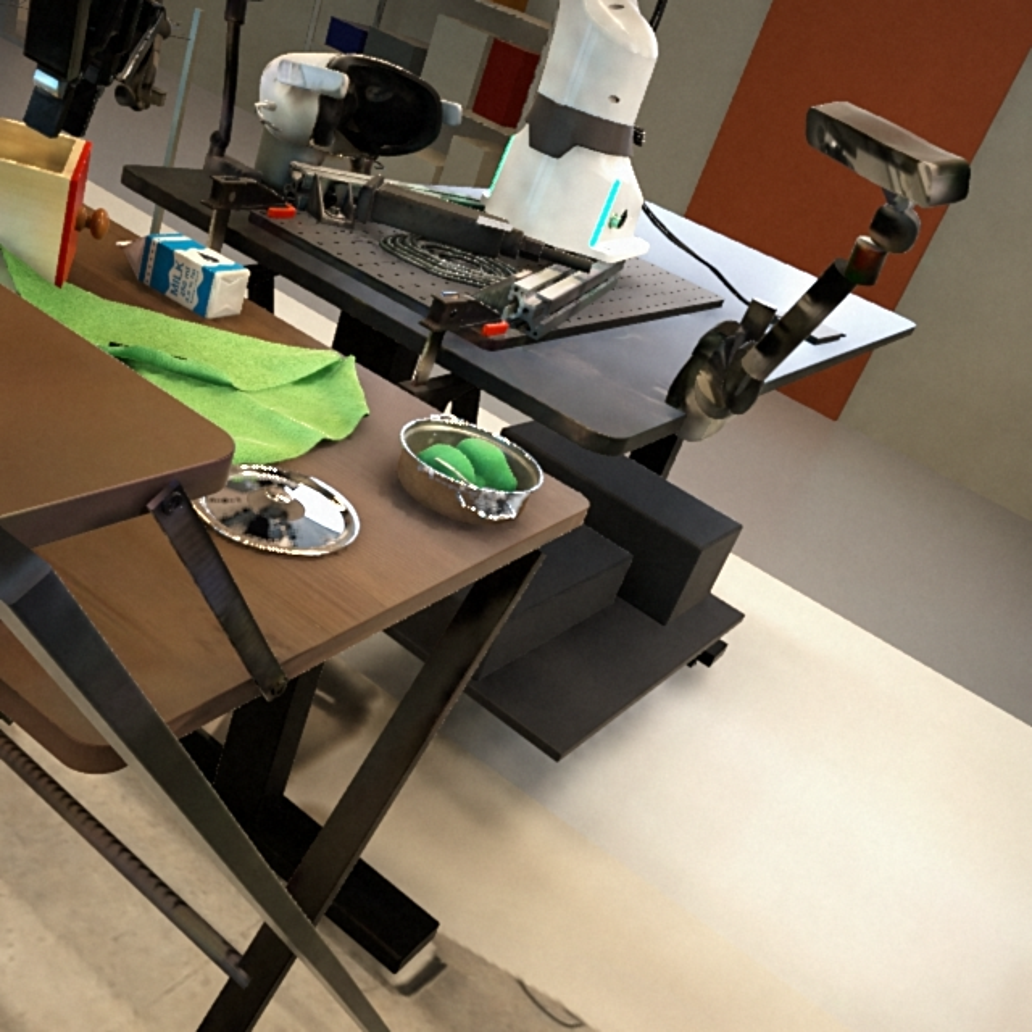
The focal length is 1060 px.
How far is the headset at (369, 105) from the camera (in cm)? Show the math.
Actual size: about 22.2 cm
Edge pixels: (259, 99), (462, 111)
Size in the image = sqrt((462 - 259)^2 + (111 - 99)^2) = 203 px
Depth = focal length * actual size / size in the image = 1060 * 22.2 / 203 = 115.9 cm
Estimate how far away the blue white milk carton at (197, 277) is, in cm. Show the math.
Actual size: about 10.2 cm
Edge pixels: (128, 241), (243, 302)
Size in the image = sqrt((243 - 128)^2 + (302 - 241)^2) = 130 px
Depth = focal length * actual size / size in the image = 1060 * 10.2 / 130 = 83.2 cm
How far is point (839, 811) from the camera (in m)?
1.84
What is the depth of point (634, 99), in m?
1.11
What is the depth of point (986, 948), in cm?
165.5
